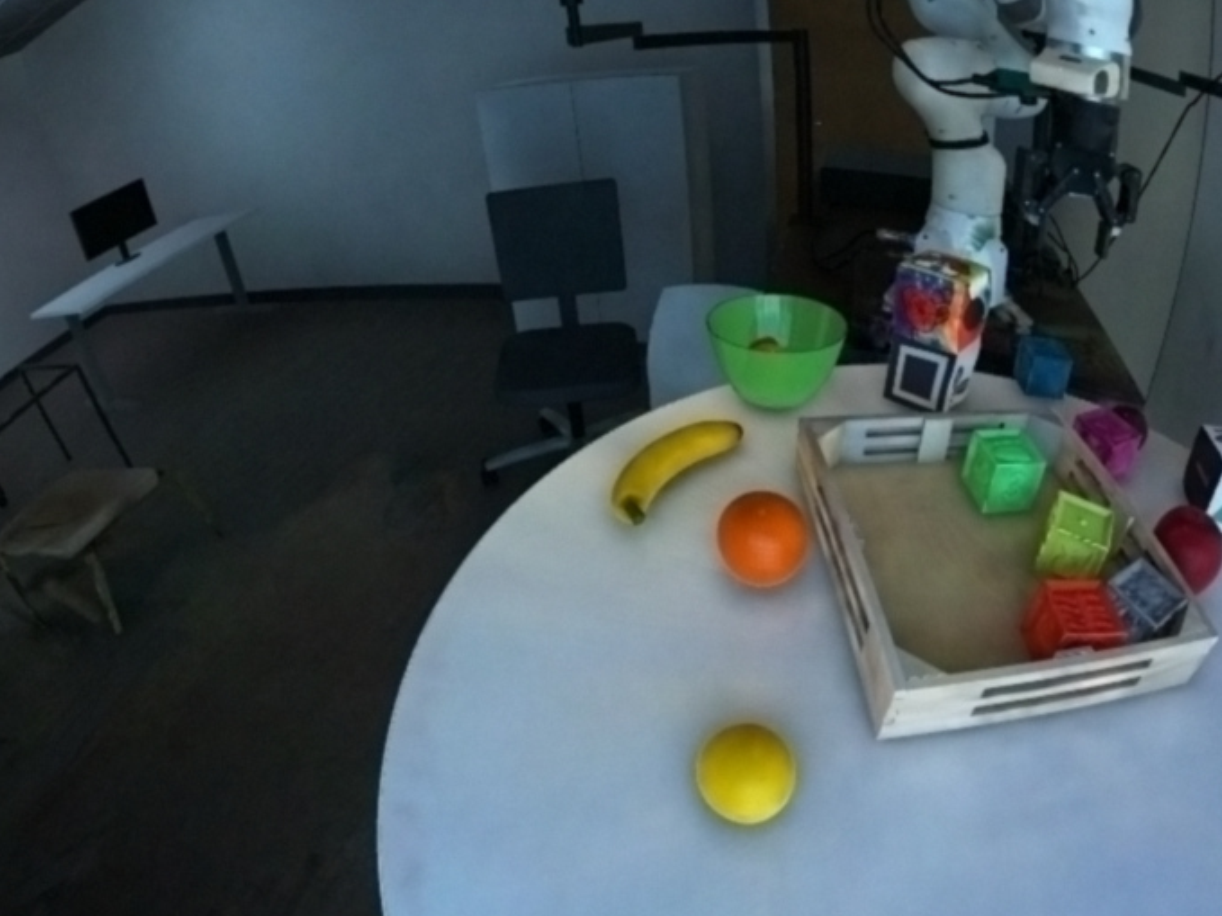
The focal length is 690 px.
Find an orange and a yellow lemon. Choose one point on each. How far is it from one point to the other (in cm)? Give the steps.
Orange: pixel (769, 540), depth ≈ 47.4 cm
Yellow lemon: pixel (747, 769), depth ≈ 34.9 cm
Difference in the image plane ≈ 12.9 cm
Depth difference = 47.4 − 34.9 = 12.5 cm
Straight-line distance = √(difference in the image plane² + depth difference²) = √(12.9² + 12.5²) = 18.0 cm
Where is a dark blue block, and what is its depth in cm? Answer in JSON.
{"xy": [1033, 369], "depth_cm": 64.5}
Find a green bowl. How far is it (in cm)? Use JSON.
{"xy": [731, 337], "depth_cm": 75.2}
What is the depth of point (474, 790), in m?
0.42
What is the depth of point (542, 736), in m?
0.45
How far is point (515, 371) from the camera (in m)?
2.11
